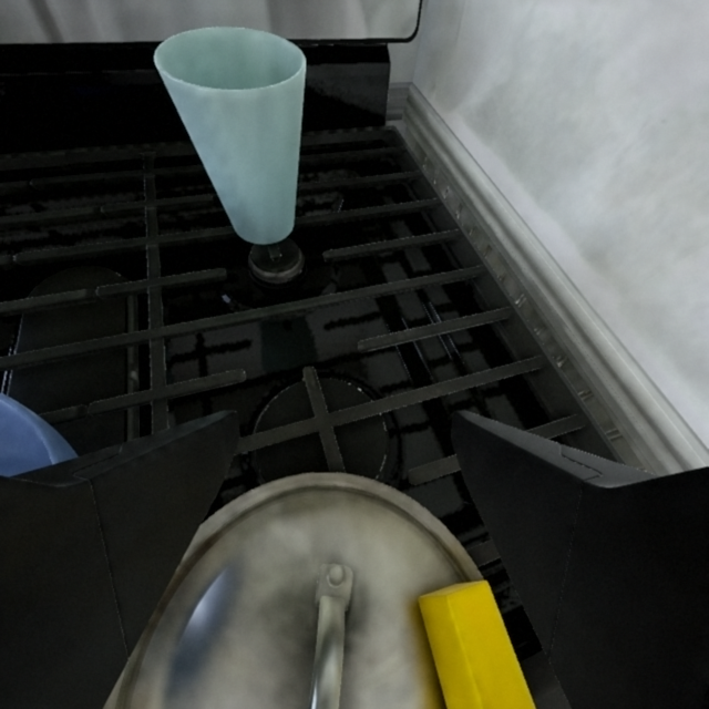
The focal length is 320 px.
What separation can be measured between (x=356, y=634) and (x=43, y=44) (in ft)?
1.65

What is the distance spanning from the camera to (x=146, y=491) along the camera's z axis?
6.3 centimetres

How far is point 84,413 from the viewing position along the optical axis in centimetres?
21.0

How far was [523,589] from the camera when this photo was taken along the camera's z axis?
66 millimetres

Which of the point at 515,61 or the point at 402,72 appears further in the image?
the point at 402,72

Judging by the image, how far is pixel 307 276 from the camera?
358 mm

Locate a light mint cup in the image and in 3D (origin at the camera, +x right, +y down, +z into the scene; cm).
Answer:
[253,131], at (-6.3, -13.9, 20.0)

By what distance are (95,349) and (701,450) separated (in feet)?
1.52

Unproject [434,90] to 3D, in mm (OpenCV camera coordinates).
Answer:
(118, -388, 473)

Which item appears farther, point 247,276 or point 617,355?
point 247,276

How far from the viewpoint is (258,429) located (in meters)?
0.25

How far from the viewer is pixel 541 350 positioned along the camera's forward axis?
0.27 meters

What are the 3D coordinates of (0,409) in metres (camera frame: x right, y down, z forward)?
(-0.178, 0.028, 0.162)

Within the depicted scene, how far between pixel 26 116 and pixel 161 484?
471mm

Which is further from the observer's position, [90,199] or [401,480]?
[90,199]

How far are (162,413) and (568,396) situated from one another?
0.967ft

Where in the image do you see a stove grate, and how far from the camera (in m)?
[42, 165], 0.331 m

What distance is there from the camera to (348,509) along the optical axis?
194mm

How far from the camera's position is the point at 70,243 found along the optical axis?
0.35 metres

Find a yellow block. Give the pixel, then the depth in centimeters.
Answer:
(481, 659), 13.9 centimeters
